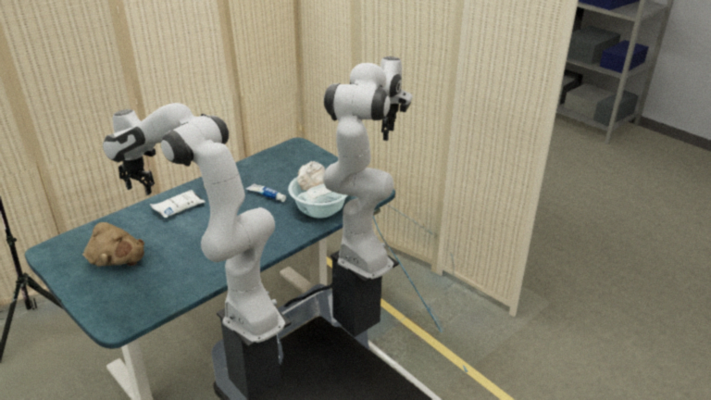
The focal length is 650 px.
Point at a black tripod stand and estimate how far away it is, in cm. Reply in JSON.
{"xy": [23, 277], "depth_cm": 305.5}
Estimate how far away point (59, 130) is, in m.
3.032
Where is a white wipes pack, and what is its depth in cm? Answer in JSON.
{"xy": [179, 200], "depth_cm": 277.0}
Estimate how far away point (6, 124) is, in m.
2.887
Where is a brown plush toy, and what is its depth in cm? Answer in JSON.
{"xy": [111, 247], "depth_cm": 241.1}
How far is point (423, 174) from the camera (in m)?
3.359
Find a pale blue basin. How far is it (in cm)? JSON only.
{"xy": [316, 208], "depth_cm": 268.5}
